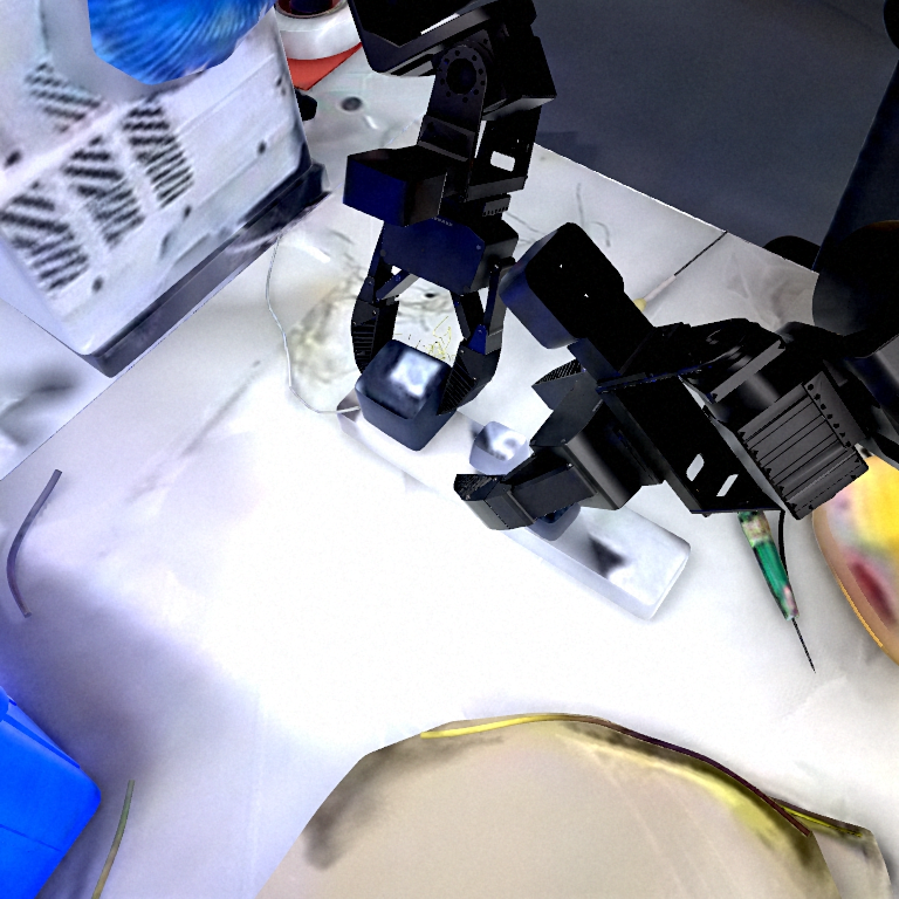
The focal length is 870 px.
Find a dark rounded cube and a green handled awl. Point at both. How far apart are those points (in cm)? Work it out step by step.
Dark rounded cube: at (412, 386), depth ~ 65.1 cm
Green handled awl: at (760, 548), depth ~ 63.6 cm
Offset in the image plane ~ 28.1 cm
Depth offset = 65.1 - 63.6 = 1.5 cm
Total distance = sqrt(offset in the image plane**2 + depth offset**2) = sqrt(28.1**2 + 1.5**2) = 28.1 cm
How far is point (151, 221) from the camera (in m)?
0.72
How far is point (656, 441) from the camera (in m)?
0.47
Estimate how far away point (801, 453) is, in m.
0.41
